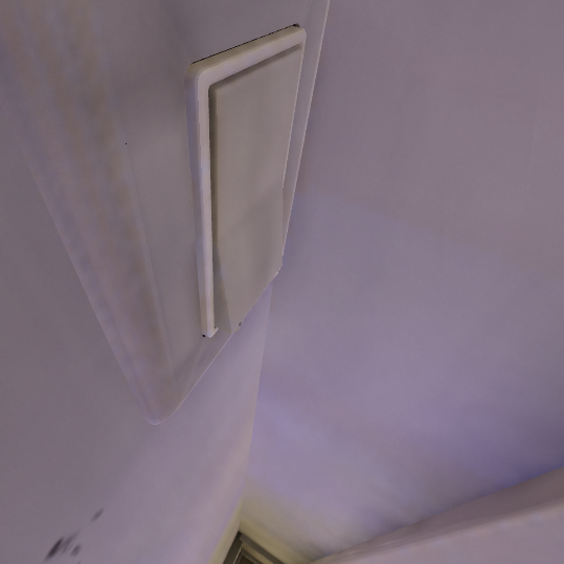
Q1. State how much farther from the camera point (487, 429) is than the light switch at (257, 104).
a: 18.9cm b: 11.0cm c: 32.4cm d: 55.6cm
A1. b: 11.0cm

Q2. State how much farther from the camera point (356, 531) is than point (106, 453).
a: 29.5cm b: 19.6cm c: 13.1cm
A2. a: 29.5cm

Q3. State how much farther from the camera point (242, 511) is than point (54, 532).
a: 57.9cm b: 39.0cm c: 86.1cm
A3. a: 57.9cm

